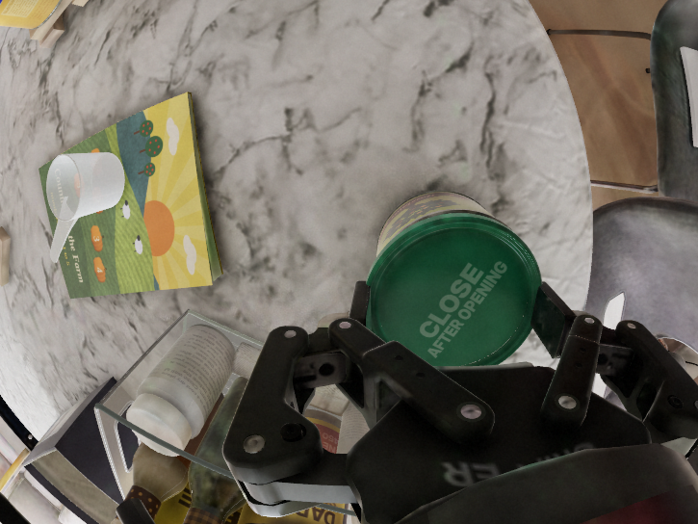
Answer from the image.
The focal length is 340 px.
**Ranking the measuring cup at 74,187 and the point at 485,47 by distance from the camera, which comes out farther? Reply in plain English.**
The more distant is the measuring cup at 74,187.

**I want to know how far the point at 468,297 is from the camera. Reply in plain English.**
Roughly 15.0 cm from the viewpoint.

**Please tell me the depth of the point at 606,284 as seen from the camera. Reply in plain English.**
Roughly 51.3 cm.

**Estimate depth: the point at 452,263. Reply in plain English.**
Maybe 14.5 cm.

